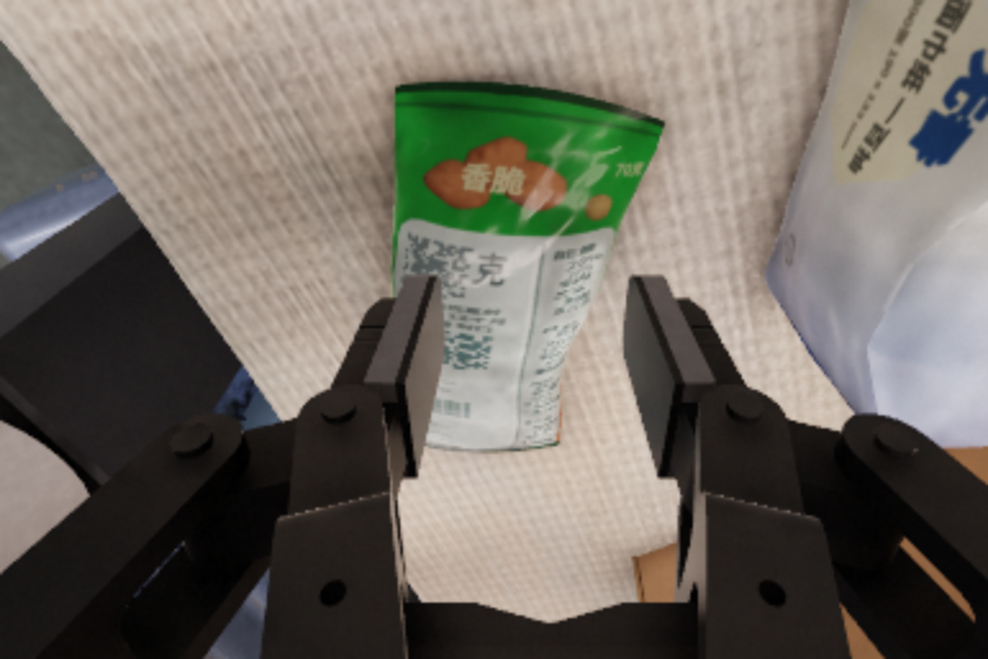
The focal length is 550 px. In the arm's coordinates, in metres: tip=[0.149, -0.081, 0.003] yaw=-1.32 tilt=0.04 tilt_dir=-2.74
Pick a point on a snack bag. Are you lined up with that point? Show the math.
Snack bag: pixel (542, 167)
Spot straight below the gripper: (527, 157)
Gap right in the image ≈ 0.006 m
Gap up in the image ≈ -0.004 m
Image right, in the arm's axes = (cos(yaw), sin(yaw)) = (cos(-1.32), sin(-1.32)) = (0.248, -0.969)
Image up, in the arm's axes = (-sin(yaw), cos(yaw)) = (0.969, 0.248)
Move = gap right × image right + gap up × image up = 0.006 × (0.248, -0.969) + (-0.004) × (0.969, 0.248) = (-0.002, -0.007) m
Target = tip + move = (0.149, -0.081) + (-0.002, -0.007) = (0.147, -0.088) m
Length of the move = √((-0.002)² + (-0.007)²) = 0.007 m
Lined up (within 0.02 m)? 0.007 < 0.02, so yes
